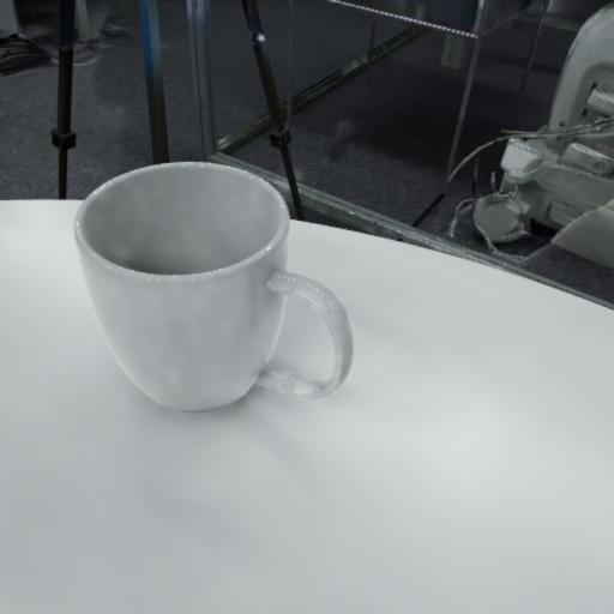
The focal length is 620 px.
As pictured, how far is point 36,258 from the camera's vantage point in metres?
0.39

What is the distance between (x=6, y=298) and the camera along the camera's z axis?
360mm

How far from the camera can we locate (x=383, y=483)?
0.28m

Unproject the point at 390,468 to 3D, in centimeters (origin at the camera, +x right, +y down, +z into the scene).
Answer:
(3.9, 7.5, 28.5)

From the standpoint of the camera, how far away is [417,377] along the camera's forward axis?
1.076ft

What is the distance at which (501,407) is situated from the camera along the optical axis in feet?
1.03

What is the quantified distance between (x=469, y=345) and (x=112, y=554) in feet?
0.69

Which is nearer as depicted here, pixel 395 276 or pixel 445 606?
pixel 445 606

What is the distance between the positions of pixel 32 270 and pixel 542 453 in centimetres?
30.9

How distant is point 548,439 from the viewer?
0.30 meters

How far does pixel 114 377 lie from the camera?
31.9 centimetres

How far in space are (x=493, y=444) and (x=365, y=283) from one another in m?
0.13

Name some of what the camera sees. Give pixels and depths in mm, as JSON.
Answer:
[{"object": "white mug", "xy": [210, 338], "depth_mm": 250}]

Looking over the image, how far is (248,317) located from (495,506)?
5.43 inches

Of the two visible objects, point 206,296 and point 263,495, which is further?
point 263,495

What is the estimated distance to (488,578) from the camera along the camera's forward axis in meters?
0.25

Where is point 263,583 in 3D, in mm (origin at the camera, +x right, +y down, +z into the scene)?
(-17, 109, 243)

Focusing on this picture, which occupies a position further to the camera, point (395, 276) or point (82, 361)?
point (395, 276)
